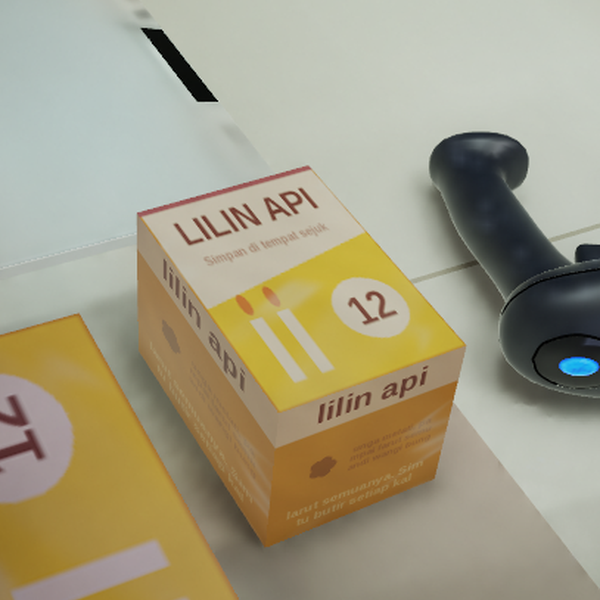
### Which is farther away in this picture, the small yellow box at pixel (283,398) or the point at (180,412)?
The point at (180,412), it's more distant.

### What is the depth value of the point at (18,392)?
10.1 inches from the camera.

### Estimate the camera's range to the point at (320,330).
Roughly 13.2 inches.

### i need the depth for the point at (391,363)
The point at (391,363) sits about 12.9 inches away.

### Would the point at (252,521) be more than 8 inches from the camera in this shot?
yes

